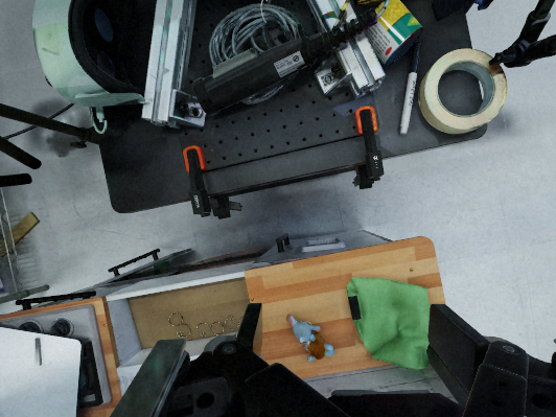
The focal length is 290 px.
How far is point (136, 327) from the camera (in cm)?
73.7
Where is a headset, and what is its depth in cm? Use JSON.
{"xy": [101, 22], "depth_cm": 42.0}
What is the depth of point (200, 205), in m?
0.43
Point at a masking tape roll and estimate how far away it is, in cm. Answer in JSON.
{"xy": [443, 117], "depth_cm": 41.5}
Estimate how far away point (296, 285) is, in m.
0.62
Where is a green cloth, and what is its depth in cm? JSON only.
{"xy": [392, 318], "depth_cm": 59.5}
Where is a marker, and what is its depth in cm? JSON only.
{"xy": [414, 72], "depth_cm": 43.0}
